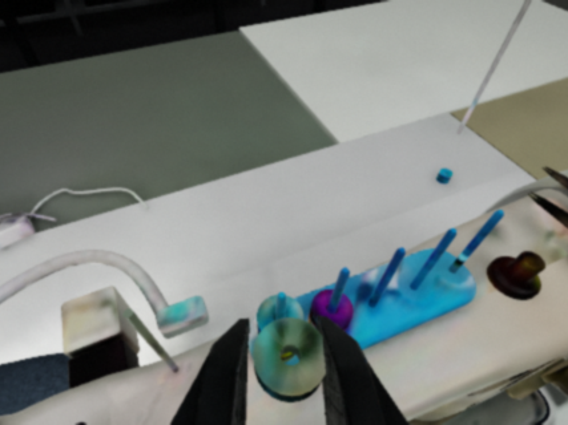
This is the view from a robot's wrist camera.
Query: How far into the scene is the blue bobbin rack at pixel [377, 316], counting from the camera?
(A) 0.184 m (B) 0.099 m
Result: (A)
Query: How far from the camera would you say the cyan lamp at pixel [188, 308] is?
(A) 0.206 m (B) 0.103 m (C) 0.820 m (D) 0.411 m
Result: (A)
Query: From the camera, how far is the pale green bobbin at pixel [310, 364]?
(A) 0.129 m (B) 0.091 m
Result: (B)
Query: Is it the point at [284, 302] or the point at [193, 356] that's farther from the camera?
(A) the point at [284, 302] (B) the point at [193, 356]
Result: (B)
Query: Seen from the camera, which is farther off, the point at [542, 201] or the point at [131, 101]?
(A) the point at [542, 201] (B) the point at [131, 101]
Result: (B)
